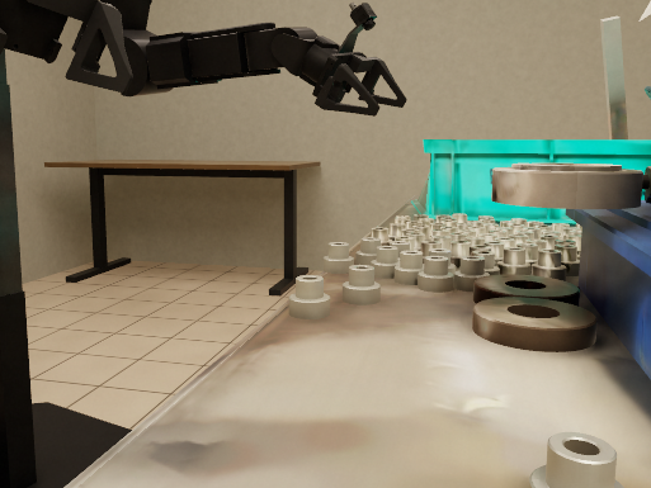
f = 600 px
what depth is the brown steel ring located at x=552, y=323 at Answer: Approx. 36.3 centimeters
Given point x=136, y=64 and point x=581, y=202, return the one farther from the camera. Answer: Point x=136, y=64
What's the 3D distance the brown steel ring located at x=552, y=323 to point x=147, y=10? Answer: Approx. 96.3 centimeters
